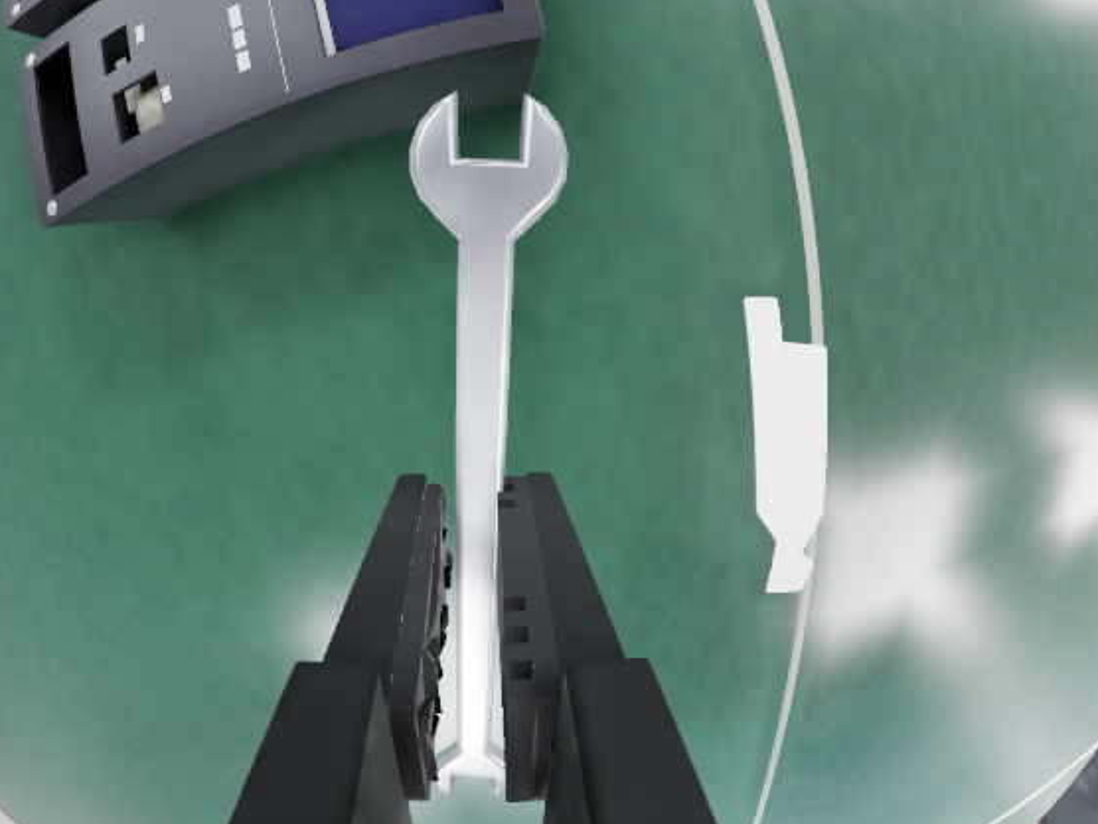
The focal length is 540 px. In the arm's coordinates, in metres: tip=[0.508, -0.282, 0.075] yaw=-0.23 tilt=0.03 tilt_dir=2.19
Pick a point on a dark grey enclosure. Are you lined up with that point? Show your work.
Dark grey enclosure: pixel (269, 58)
Going straight down, the gripper lands at: (484, 392)
Error right in the image ≈ -0.032 m
Error up in the image ≈ 0.070 m
Image right, in the arm's axes = (cos(yaw), sin(yaw)) = (cos(-0.23), sin(-0.23)) = (0.974, -0.228)
Image up, in the arm's axes = (-sin(yaw), cos(yaw)) = (0.228, 0.974)
Move = error right * image right + error up * image up = -0.032 * (0.974, -0.228) + 0.070 * (0.228, 0.974) = (-0.015, 0.075) m
Target = tip + move = (0.508, -0.282) + (-0.015, 0.075) = (0.493, -0.207) m
Distance to move = sqrt((-0.015)^2 + 0.075^2) = 0.076 m
Lined up (within 0.02 m)? 0.076 >= 0.02, so no
